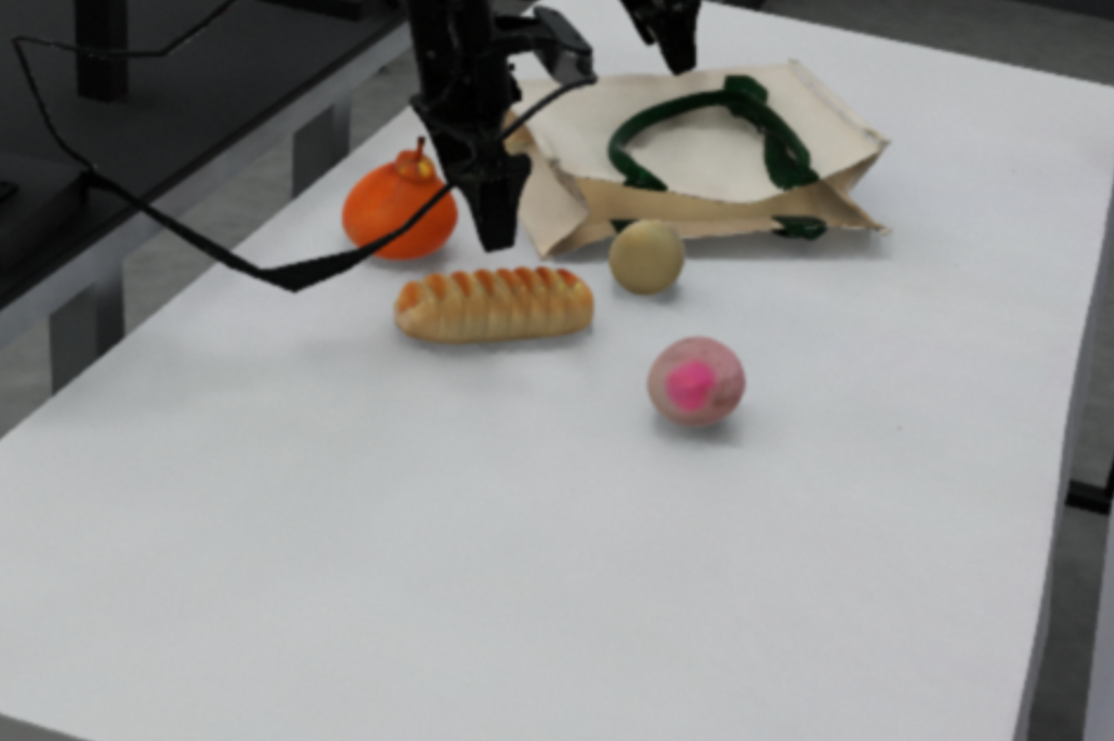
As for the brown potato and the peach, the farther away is the brown potato.
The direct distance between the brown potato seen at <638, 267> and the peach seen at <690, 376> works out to 0.2 m.
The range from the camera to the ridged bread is 1.3 m.
